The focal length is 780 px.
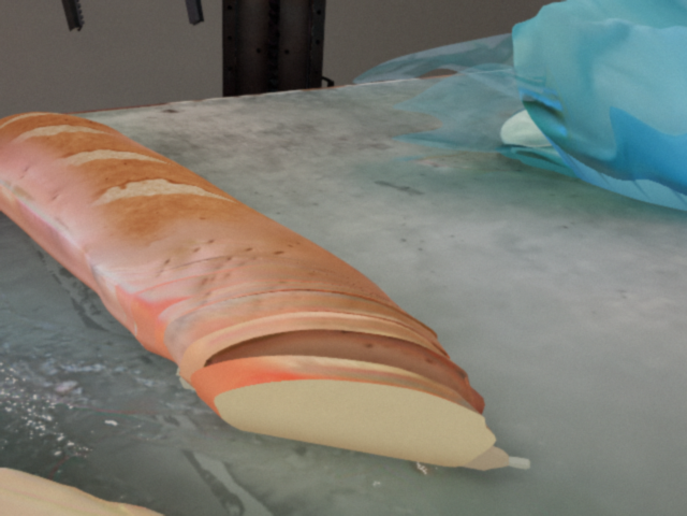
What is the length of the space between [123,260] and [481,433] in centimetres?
22.3

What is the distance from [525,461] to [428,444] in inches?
1.72

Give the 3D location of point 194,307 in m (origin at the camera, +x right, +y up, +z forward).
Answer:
(-0.074, -0.025, 0.389)

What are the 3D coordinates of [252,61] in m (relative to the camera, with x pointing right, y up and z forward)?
(-0.129, 0.280, 1.113)

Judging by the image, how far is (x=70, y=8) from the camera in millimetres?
559

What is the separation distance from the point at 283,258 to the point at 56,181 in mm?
207

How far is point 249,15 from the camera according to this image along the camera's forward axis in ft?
3.560

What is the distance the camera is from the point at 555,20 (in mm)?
648

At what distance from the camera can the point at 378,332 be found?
0.342 meters

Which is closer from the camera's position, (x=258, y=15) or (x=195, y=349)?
(x=195, y=349)

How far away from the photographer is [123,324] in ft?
1.423

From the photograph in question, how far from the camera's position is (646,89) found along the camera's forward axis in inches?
26.30

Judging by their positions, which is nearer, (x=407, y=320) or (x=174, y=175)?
(x=407, y=320)

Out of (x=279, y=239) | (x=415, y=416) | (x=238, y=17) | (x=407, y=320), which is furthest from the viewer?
(x=238, y=17)

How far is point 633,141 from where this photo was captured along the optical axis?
648mm

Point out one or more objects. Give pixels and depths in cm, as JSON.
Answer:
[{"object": "long bread loaf", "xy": [59, 173], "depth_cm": 52.3}, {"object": "bread slice", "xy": [346, 413], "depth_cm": 34.0}]

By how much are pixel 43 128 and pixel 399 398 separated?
0.390 meters

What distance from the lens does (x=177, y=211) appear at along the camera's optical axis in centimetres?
45.3
